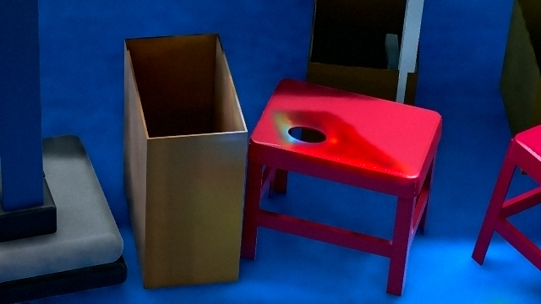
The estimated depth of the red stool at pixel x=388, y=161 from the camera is 4.4 m.
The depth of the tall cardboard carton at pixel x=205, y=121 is 4.8 m.
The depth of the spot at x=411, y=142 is 4.5 m.
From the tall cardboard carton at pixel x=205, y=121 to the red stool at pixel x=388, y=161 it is 0.6 m.
